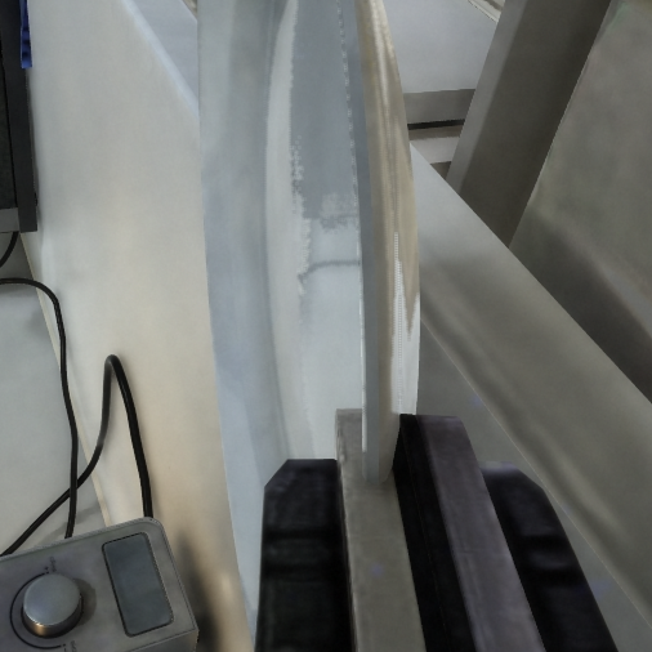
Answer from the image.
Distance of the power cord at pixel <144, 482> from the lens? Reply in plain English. Roughly 57.5 cm.
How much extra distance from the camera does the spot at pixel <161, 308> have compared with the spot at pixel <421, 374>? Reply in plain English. It's 20.7 cm deeper.
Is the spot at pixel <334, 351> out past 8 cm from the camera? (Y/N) Y
